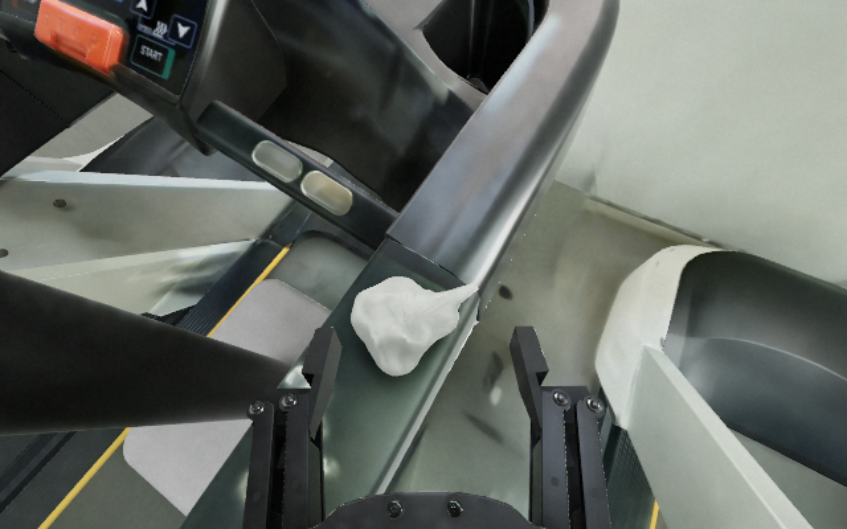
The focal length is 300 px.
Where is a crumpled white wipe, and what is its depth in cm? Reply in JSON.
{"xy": [392, 335], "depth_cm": 15.0}
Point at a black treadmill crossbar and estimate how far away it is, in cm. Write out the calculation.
Location: (258, 142)
Endpoints: (282, 191), (306, 154)
Span in the image = sqrt((306 - 282)^2 + (191 - 154)^2) = 44 px
Actual span: about 4.1 cm
Distance = focal length * actual span / span in the image = 300 * 4.1 / 44 = 28.0 cm
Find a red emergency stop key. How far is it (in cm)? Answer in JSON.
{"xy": [82, 27], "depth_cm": 29.3}
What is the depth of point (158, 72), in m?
0.280
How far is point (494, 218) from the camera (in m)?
0.210
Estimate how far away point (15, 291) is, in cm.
24.1
